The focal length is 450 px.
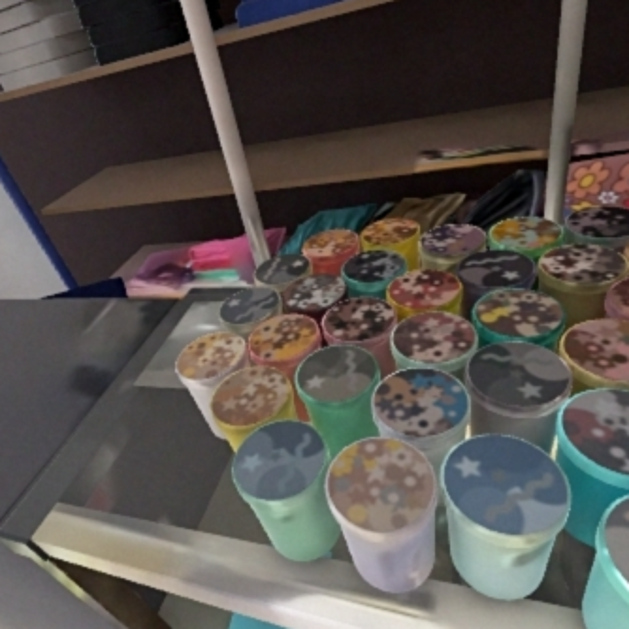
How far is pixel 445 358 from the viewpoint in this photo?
0.26 meters

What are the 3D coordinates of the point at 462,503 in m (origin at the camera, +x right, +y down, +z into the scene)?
(0.060, 0.078, 0.186)

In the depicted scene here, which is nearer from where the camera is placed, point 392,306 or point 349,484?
point 349,484

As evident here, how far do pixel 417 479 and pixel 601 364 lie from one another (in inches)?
4.45

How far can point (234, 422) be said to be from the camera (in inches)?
9.67

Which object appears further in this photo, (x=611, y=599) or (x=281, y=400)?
(x=281, y=400)

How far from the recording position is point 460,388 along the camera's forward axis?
23.5 centimetres

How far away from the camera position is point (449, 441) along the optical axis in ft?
0.72

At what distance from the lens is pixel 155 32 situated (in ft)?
3.43

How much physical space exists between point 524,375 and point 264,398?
0.454 feet

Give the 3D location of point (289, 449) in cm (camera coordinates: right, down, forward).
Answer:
(-1.3, 6.9, 22.4)

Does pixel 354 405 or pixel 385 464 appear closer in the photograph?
pixel 385 464

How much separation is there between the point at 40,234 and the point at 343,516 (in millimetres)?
1570

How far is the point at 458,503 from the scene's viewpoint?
0.19 m

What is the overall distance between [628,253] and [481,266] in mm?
87

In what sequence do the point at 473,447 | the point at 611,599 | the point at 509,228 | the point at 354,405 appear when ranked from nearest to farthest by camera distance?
the point at 611,599
the point at 473,447
the point at 354,405
the point at 509,228

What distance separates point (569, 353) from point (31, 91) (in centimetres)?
143.5

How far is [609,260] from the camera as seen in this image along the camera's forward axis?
0.30 m

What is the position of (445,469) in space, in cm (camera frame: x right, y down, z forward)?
(5.7, 6.9, 20.0)

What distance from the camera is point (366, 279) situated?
1.100 feet

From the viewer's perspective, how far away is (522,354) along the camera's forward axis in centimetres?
24.6

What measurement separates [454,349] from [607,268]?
0.12m

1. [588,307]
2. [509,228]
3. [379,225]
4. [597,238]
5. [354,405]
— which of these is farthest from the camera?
[379,225]
